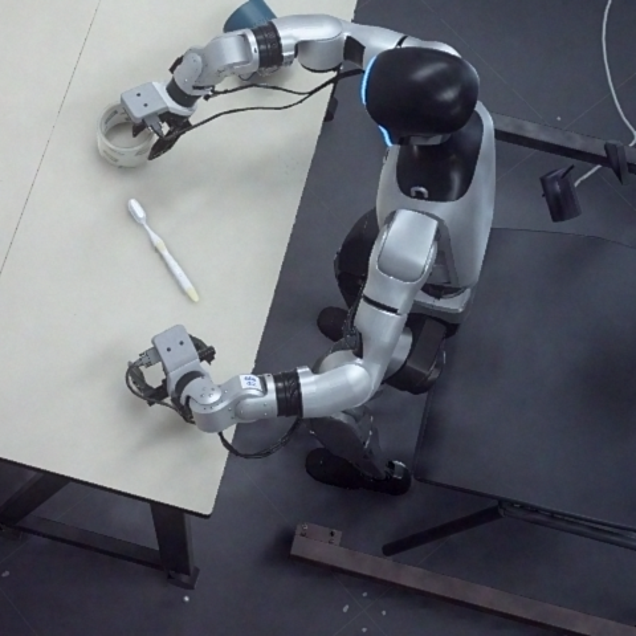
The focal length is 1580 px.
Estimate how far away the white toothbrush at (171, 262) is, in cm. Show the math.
True size ~ 18.9 cm
Edge pixels: (129, 200), (197, 301)
Apparent size = sqrt((197 - 129)**2 + (301 - 200)**2) = 122 px
Distance = focal length * true size / apparent size = 1580 * 18.9 / 122 = 244.8 cm
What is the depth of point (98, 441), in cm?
224.5
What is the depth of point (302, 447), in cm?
307.6
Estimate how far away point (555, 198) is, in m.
2.631
